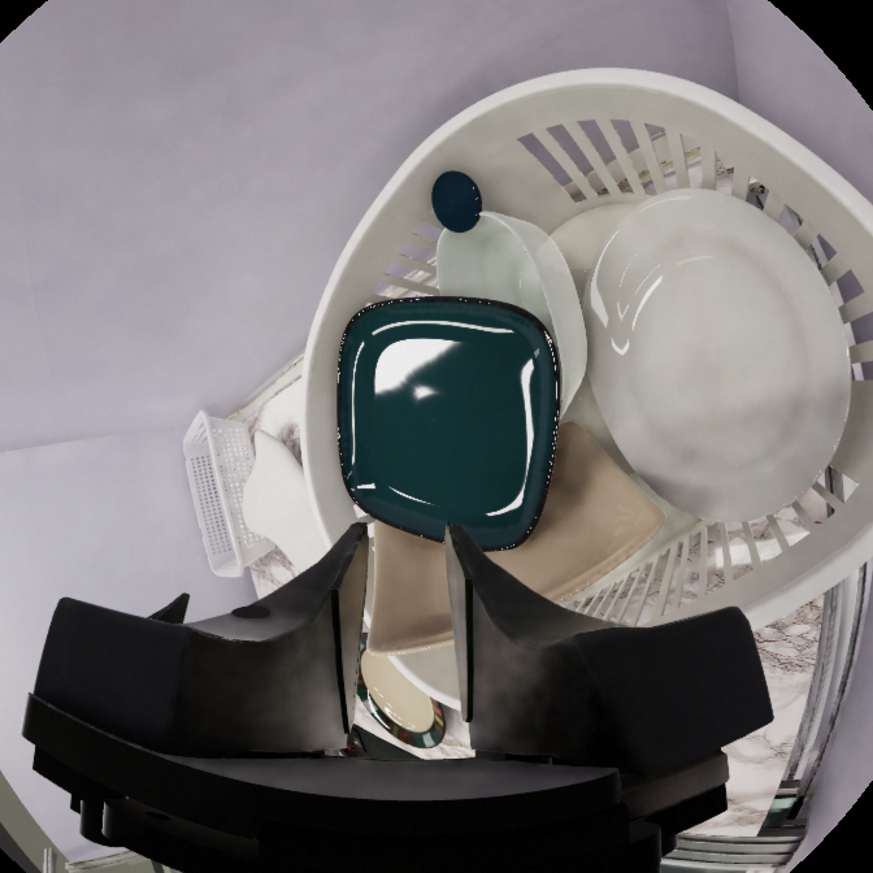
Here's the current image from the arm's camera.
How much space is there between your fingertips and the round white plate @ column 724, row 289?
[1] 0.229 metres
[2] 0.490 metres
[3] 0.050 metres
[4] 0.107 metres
[1]
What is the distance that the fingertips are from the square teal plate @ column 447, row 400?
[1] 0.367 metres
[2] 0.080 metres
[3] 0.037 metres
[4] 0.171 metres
[4]
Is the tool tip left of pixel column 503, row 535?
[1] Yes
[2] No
[1]
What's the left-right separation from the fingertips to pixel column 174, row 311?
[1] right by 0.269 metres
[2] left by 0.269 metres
[2]
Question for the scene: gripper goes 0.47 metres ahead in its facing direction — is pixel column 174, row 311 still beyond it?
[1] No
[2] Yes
[1]
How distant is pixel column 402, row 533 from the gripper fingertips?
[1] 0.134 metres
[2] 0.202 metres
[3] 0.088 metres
[2]
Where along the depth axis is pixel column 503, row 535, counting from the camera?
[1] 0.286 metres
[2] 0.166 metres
[1]
